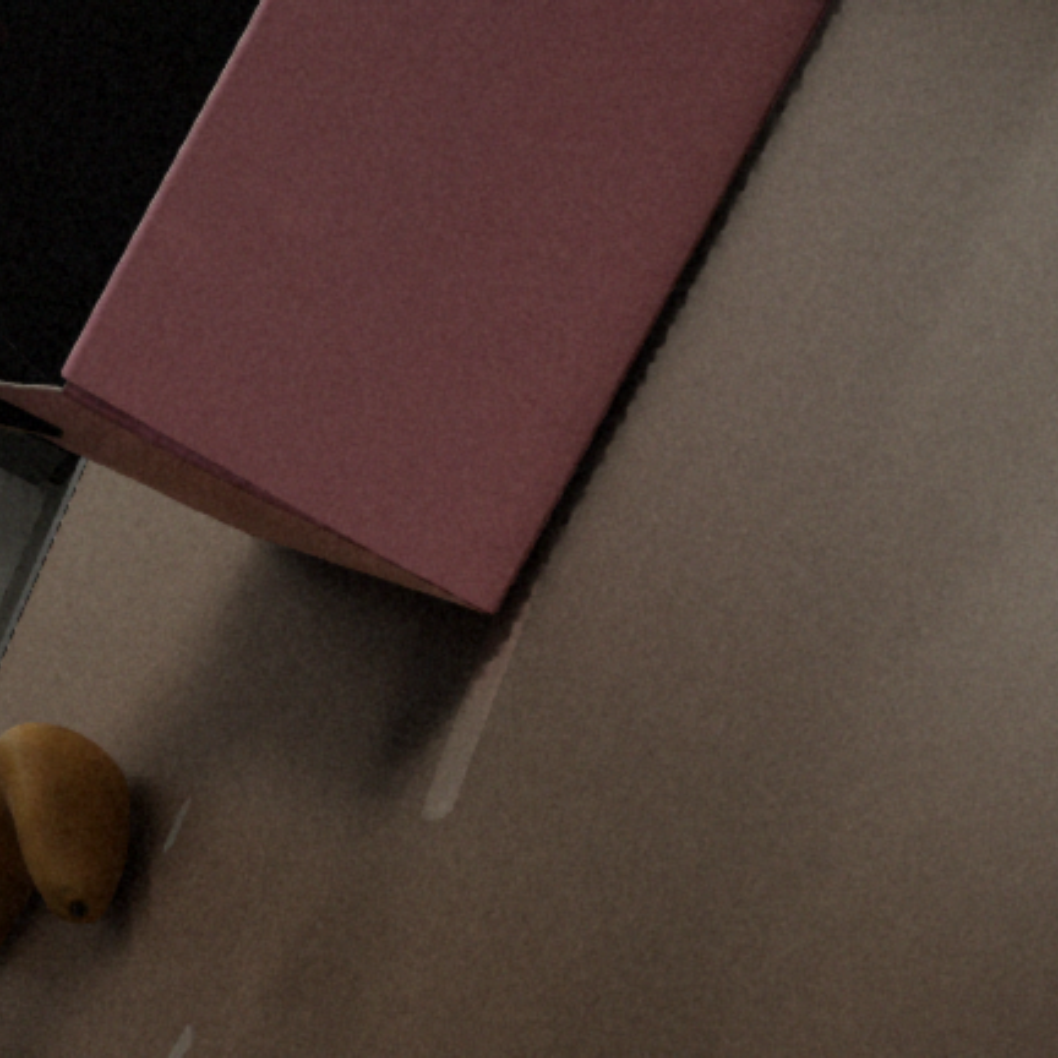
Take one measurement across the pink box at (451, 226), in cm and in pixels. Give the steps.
Actual size ≈ 11.7 cm
Endpoints: (210, 95), (648, 334)
Size in the image = sqrt((648 - 210)^2 + (334 - 95)^2) = 499 px
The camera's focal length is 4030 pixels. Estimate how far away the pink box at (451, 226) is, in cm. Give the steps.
Distance from the camera = focal length * actual size / size in the image = 4030 * 11.7 / 499 = 94.5 cm
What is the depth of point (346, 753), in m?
1.02
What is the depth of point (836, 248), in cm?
85.2
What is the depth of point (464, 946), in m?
0.85
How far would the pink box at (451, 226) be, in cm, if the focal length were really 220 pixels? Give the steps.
Distance from the camera = focal length * actual size / size in the image = 220 * 11.7 / 499 = 5.2 cm
